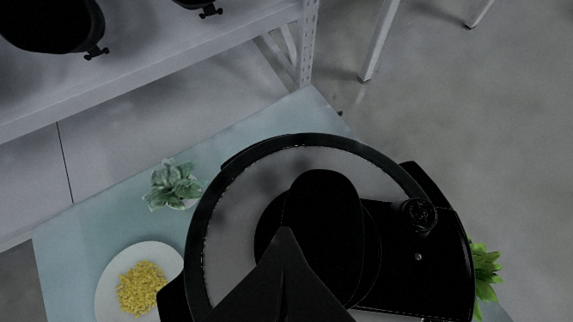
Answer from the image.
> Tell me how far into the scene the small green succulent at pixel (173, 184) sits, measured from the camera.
43.6 cm
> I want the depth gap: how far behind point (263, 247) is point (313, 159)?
5.0 cm
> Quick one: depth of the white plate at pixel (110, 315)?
40.8 cm
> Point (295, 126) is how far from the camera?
55.9 cm
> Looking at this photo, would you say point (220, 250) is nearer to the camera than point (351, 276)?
nope
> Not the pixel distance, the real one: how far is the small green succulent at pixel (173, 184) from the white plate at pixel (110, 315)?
22.6 cm
